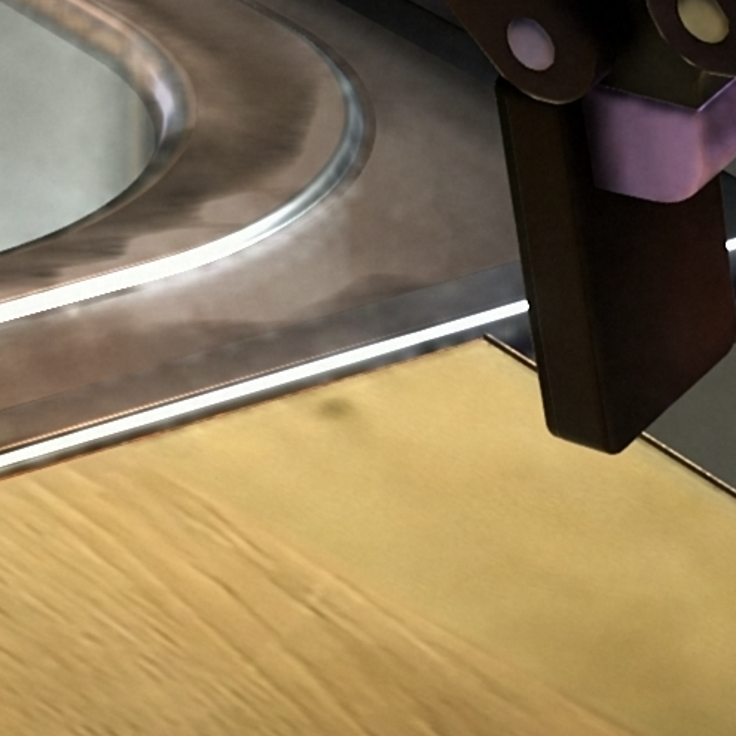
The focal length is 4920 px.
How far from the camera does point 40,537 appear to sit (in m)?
0.83

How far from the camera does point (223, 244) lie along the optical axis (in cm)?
95.0

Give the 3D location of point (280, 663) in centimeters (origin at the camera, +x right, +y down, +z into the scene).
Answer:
(-1.4, 4.8, 79.5)

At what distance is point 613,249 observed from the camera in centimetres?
42.7

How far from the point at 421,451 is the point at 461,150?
0.15 metres

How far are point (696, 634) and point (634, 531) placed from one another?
0.04 meters

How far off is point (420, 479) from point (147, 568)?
0.06 meters

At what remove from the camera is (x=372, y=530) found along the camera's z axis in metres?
0.84

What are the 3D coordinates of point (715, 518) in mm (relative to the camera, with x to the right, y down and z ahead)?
(60, 26, 842)

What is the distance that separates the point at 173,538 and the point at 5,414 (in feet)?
0.22

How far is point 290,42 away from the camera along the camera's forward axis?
1040mm

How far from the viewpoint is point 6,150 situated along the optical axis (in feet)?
3.57

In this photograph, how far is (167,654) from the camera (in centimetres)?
79.6

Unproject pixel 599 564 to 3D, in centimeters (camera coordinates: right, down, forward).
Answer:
(3.9, 3.3, 82.7)

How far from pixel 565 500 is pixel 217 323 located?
10.2cm

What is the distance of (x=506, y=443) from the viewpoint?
34.07 inches

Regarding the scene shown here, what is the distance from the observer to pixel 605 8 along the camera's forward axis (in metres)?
0.41

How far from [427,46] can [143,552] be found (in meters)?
0.24
